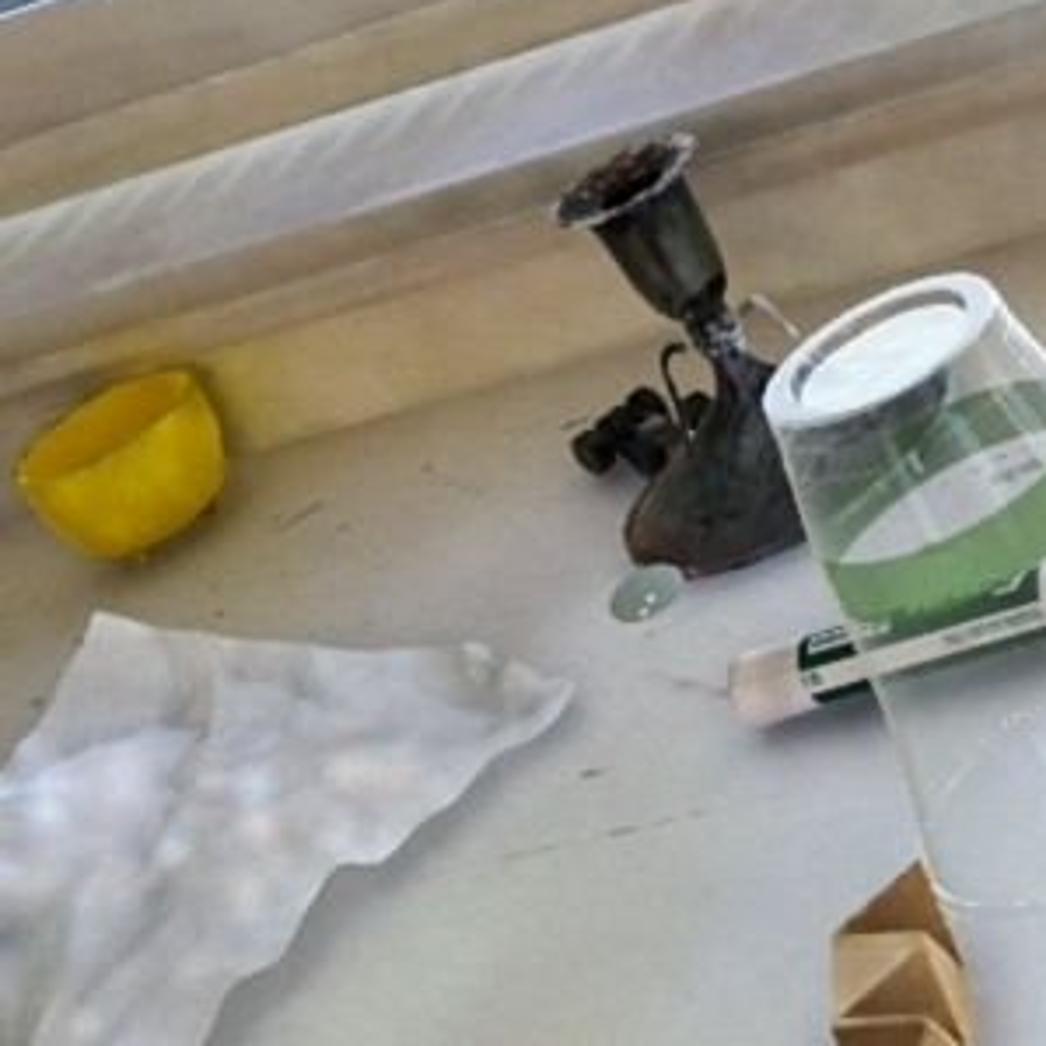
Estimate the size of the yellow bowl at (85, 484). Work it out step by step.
Actual size ≈ 5.6 cm
Edges: (45, 524), (213, 415)
Size in pixels = √((213 − 45)² + (524 − 415)²) = 200 px
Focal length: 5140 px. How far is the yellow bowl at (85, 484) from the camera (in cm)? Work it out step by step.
Distance = focal length × actual size / size in pixels = 5140 × 5.6 / 200 = 143.9 cm
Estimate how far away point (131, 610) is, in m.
1.429
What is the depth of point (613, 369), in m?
1.417
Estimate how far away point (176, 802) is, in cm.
128.8
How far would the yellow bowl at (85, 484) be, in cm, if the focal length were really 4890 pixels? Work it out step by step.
Distance = focal length × actual size / size in pixels = 4890 × 5.6 / 200 = 136.9 cm
